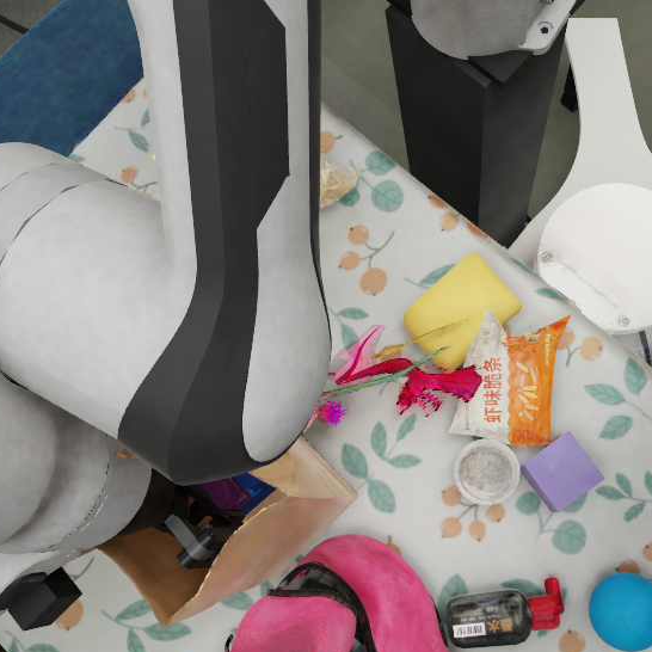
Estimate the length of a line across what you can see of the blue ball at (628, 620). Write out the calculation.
Real size ≈ 6.3 cm
Endpoints: (628, 573), (628, 651)
Size in the image = 651 - 573 = 78 px
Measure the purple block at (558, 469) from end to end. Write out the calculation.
Real size ≈ 5.1 cm
Endpoints: (543, 449), (579, 497)
Size in the image = √((579 - 543)² + (497 - 449)²) = 60 px
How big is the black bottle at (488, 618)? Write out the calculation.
Real size ≈ 7.2 cm
Endpoints: (448, 624), (531, 613)
Size in the image = √((531 - 448)² + (624 - 613)²) = 84 px
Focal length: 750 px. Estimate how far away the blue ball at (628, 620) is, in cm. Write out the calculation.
Depth = focal length × real size / size in the image = 750 × 6.3 / 78 = 60.6 cm
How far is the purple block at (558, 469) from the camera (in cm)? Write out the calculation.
Depth = focal length × real size / size in the image = 750 × 5.1 / 60 = 63.7 cm
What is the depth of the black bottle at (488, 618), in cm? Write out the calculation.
Depth = focal length × real size / size in the image = 750 × 7.2 / 84 = 64.3 cm
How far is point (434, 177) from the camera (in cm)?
110.1
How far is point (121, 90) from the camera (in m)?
0.80
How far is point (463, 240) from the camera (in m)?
0.74
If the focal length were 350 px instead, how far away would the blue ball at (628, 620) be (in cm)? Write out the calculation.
Depth = focal length × real size / size in the image = 350 × 6.3 / 78 = 28.3 cm
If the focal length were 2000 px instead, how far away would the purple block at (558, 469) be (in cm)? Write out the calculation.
Depth = focal length × real size / size in the image = 2000 × 5.1 / 60 = 170.0 cm
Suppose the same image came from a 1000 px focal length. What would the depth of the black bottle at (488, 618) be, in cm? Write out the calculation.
Depth = focal length × real size / size in the image = 1000 × 7.2 / 84 = 85.7 cm
